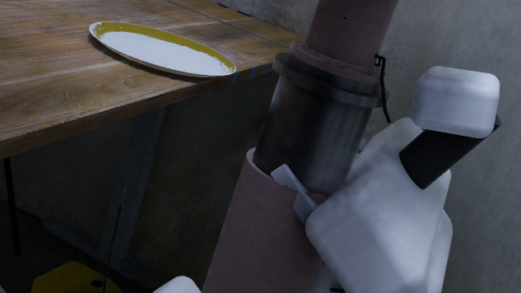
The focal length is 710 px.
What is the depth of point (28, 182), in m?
2.290
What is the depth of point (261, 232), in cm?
96.2
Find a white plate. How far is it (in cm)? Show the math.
Pixel: (177, 62)
Opposite edges: (88, 29), (235, 71)
Span in the image = sqrt((235 - 88)^2 + (71 - 29)^2) = 153 px
Actual span ≈ 25.9 cm
Distance = focal length * actual span / span in the image = 710 * 25.9 / 153 = 120.2 cm
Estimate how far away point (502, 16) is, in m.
1.749
